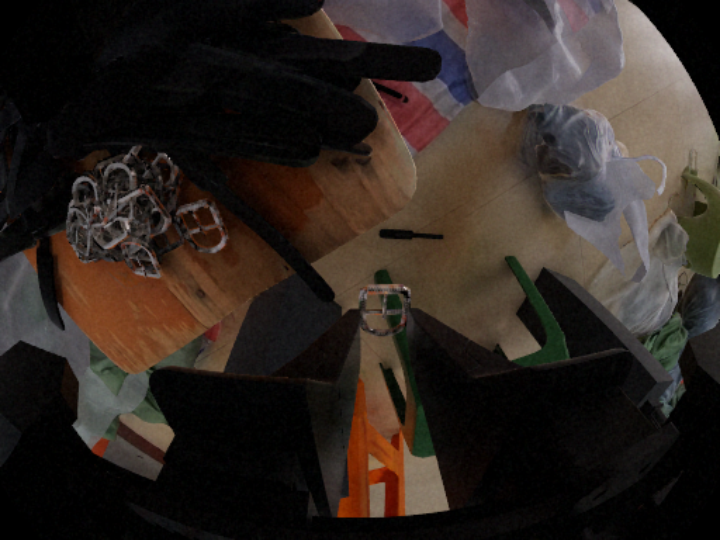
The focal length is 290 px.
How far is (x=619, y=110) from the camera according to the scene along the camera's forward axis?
409 millimetres

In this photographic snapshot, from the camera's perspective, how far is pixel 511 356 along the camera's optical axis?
73.3cm

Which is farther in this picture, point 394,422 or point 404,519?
point 394,422

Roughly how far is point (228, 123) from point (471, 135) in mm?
494

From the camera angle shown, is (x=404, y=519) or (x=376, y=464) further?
(x=376, y=464)

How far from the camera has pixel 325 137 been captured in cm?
7.8

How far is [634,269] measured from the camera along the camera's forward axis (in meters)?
0.592

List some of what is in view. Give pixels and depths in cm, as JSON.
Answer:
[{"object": "small silver metal buckle", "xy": [407, 290], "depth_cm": 10.2}, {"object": "single black strap", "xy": [388, 232], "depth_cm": 52.8}, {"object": "plastic bag", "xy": [595, 206], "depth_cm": 36.6}]

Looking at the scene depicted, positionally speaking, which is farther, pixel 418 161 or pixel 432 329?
pixel 418 161

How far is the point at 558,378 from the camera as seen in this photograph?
0.118 feet

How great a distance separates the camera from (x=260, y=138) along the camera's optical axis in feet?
0.239

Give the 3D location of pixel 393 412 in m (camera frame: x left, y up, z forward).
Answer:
(-0.101, -0.438, 0.808)

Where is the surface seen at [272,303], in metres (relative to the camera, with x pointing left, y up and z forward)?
(0.148, -0.056, 0.468)

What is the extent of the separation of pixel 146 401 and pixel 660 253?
1.614 m

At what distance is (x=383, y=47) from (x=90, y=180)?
117mm

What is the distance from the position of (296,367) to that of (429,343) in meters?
0.039

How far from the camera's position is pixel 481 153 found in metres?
0.468

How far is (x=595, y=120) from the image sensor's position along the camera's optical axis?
0.315 meters
